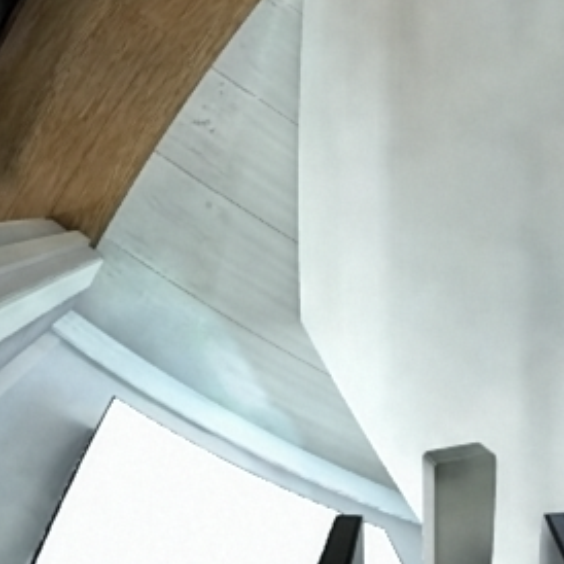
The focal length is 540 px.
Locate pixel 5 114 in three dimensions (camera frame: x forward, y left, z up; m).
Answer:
(1.010, 0.599, 0.306)

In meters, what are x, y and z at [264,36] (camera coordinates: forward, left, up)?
(1.023, 0.052, 0.490)

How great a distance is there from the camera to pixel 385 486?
1.209 meters

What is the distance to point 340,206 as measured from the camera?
0.618m

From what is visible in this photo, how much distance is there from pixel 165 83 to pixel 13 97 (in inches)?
13.32

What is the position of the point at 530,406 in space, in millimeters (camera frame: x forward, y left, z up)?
(213, -102, -58)

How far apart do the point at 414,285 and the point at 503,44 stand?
187 millimetres

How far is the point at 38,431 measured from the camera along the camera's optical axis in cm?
67.8

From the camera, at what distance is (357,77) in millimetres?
513

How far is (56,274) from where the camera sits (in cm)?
79.3

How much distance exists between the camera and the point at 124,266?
108.1 cm

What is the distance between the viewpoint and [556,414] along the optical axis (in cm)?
19.1

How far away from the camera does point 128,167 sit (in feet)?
3.440

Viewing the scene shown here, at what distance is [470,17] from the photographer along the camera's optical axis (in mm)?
243
